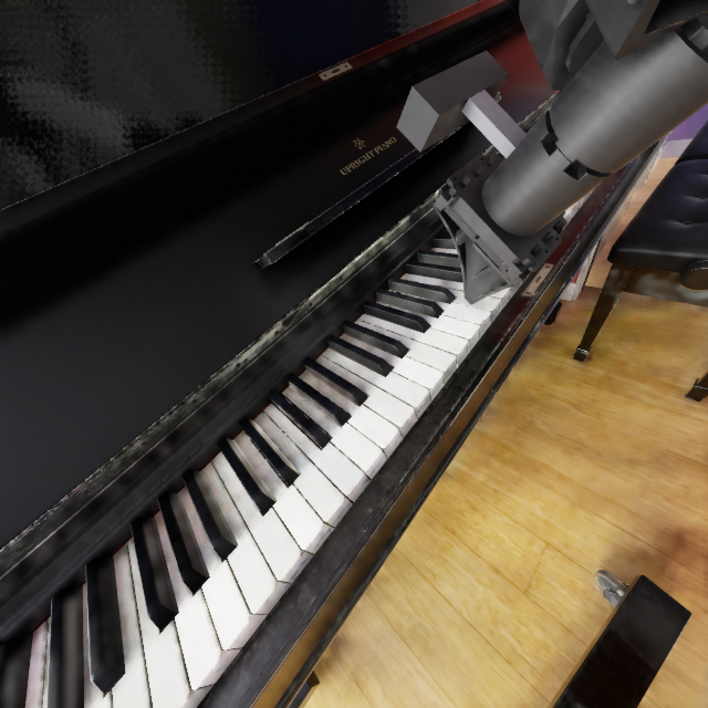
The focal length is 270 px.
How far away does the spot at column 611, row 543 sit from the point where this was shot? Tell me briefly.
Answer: Maybe 26.4 inches.
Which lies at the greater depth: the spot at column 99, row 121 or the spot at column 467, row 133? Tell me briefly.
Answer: The spot at column 467, row 133, I'd say.
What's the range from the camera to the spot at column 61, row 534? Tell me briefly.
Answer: Somewhere near 8.8 inches.
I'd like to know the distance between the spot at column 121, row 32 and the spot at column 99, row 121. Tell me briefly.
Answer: Straight line: 3.0 inches.
